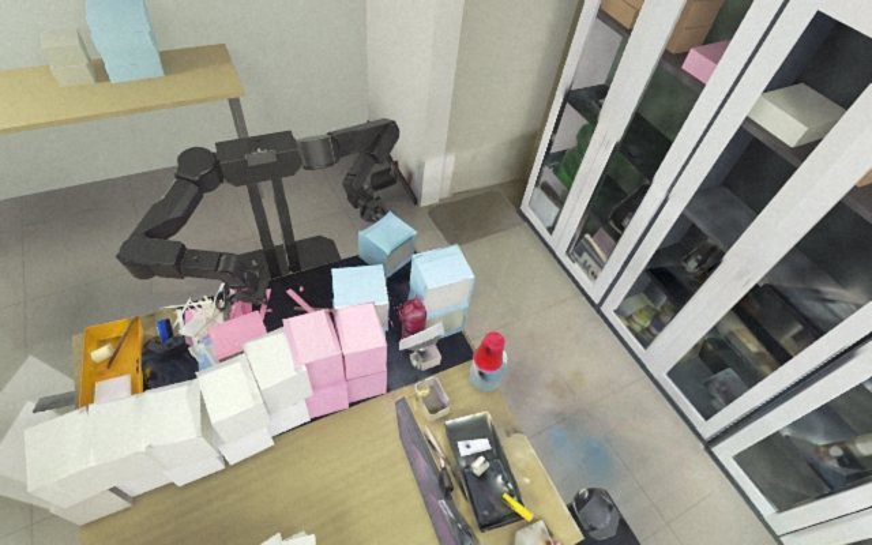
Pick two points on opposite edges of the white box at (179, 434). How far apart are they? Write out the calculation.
True size ≈ 21.2 cm
Edges: (166, 385), (187, 464)
Size in pixels = √((187 - 166)² + (464 - 385)²) = 82 px
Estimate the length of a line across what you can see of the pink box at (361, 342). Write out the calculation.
True size ≈ 21.6 cm
Edges: (353, 305), (369, 374)
Size in pixels = √((369 - 353)² + (374 - 305)²) = 71 px
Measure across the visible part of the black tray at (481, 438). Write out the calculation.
True size ≈ 14.8 cm
Edges: (460, 478), (507, 462)
Size in pixels = √((507 - 460)² + (478 - 462)²) = 50 px
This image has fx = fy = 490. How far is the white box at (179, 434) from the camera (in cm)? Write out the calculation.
Depth = focal length · true size / size in pixels = 490 · 21.2 / 82 = 126.7 cm
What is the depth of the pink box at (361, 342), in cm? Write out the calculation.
Depth = focal length · true size / size in pixels = 490 · 21.6 / 71 = 149.1 cm
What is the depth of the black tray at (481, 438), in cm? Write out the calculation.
Depth = focal length · true size / size in pixels = 490 · 14.8 / 50 = 145.0 cm
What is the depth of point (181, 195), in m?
1.562
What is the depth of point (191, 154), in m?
1.621
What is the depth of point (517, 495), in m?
1.402
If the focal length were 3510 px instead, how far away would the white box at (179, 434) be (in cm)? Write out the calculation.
Depth = focal length · true size / size in pixels = 3510 · 21.2 / 82 = 907.5 cm
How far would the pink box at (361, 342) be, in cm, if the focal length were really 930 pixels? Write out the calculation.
Depth = focal length · true size / size in pixels = 930 · 21.6 / 71 = 282.9 cm
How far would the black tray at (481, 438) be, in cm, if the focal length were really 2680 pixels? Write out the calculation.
Depth = focal length · true size / size in pixels = 2680 · 14.8 / 50 = 793.3 cm
